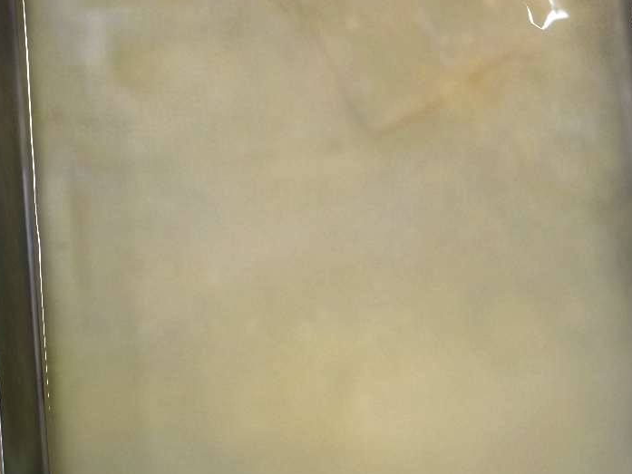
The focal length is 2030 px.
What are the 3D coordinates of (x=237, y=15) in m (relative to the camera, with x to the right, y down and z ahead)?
(-0.022, -0.061, 0.557)

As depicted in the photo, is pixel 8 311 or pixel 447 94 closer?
pixel 8 311

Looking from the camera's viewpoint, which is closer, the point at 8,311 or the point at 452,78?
the point at 8,311

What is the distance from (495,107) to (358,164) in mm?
40

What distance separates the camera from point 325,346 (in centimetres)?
54.1

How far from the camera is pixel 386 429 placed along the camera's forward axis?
537 mm

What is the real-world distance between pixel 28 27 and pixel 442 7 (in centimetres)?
11.4

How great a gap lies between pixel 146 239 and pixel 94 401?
0.046 meters

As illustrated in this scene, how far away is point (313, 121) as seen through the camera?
0.551m

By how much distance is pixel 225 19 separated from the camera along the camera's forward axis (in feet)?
1.826

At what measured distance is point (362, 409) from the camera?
0.538 metres

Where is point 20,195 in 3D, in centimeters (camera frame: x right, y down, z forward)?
(-7.9, -1.1, 53.9)

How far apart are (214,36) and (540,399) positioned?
0.133 metres

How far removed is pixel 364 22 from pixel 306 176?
0.149ft

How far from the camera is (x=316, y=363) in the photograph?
0.540 m

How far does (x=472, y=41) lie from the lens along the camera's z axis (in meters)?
0.553

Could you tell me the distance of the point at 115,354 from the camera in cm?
54.1

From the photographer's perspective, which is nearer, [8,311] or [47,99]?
[8,311]

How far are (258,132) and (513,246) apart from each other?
0.075 meters

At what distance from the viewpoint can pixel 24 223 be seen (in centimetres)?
54.0

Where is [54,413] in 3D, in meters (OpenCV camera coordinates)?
(-0.069, 0.047, 0.539)
